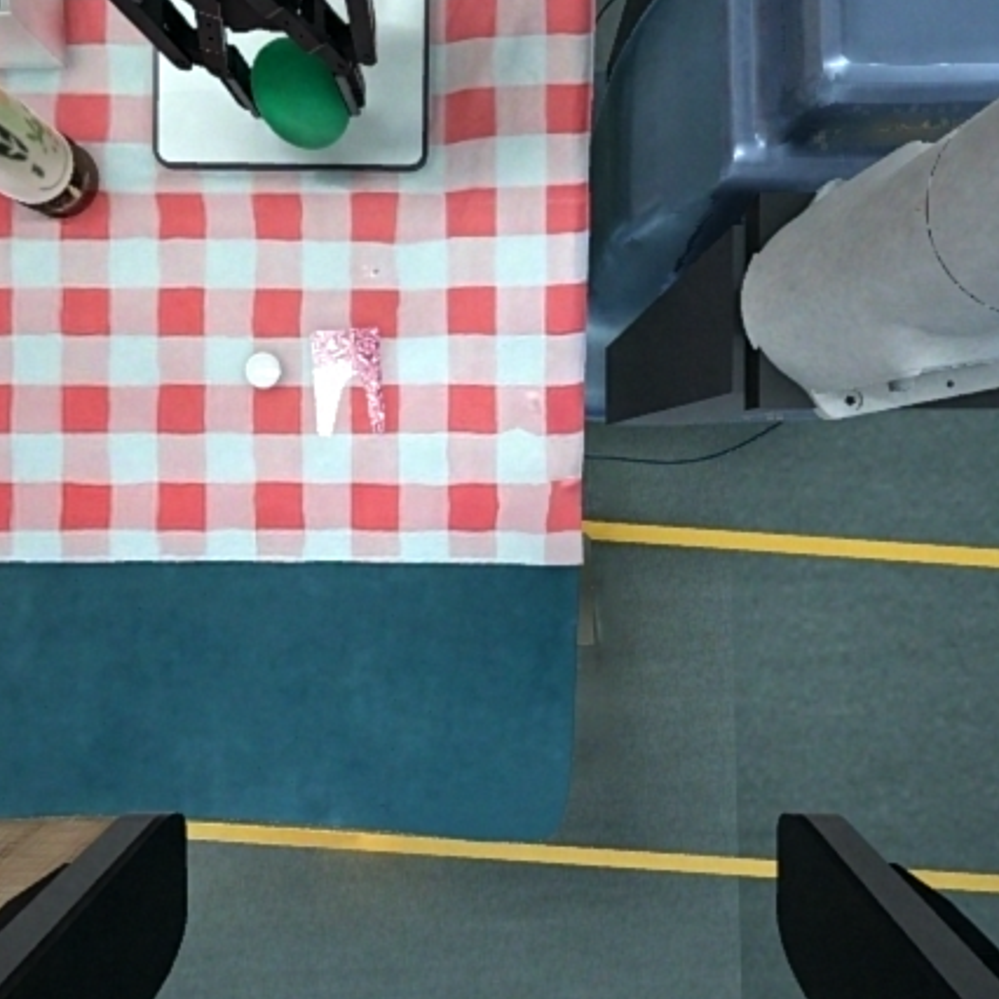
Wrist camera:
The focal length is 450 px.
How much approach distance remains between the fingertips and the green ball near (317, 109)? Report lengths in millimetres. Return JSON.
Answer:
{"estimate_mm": 231}
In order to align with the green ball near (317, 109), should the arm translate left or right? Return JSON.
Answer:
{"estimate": "left"}
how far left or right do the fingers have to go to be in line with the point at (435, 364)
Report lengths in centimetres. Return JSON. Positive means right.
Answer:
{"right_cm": -4.7}
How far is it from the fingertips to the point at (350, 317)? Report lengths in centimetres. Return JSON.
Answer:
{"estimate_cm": 37.2}
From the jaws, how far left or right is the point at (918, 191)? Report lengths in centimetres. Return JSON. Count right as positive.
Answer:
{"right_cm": 21.7}
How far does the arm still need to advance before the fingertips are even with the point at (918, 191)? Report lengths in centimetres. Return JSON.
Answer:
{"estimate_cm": 16.1}
